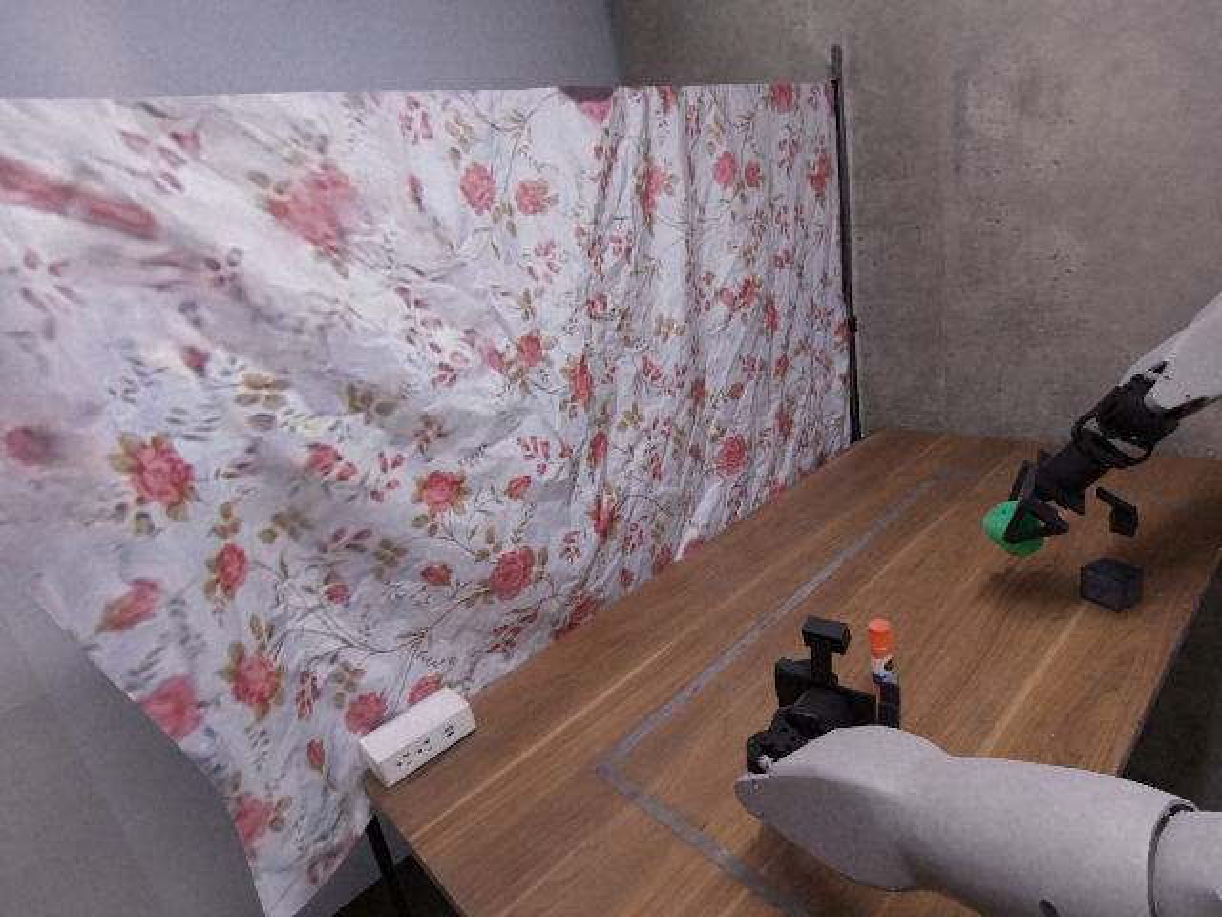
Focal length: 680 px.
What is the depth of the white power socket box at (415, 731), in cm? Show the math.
Real size ≈ 7.9 cm
Endpoints: (403, 712), (434, 758)
Size in pixels = sqrt((434 - 403)^2 + (758 - 712)^2) = 55 px
Depth = focal length * real size / size in pixels = 680 * 7.9 / 55 = 97.7 cm
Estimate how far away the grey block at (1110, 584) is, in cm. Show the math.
Real size ≈ 6.9 cm
Endpoints: (1103, 607), (1118, 561)
Size in pixels = sqrt((1118 - 1103)^2 + (607 - 561)^2) = 48 px
Depth = focal length * real size / size in pixels = 680 * 6.9 / 48 = 97.8 cm
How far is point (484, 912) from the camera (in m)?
0.710
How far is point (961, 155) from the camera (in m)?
1.466
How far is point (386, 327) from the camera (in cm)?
83.2
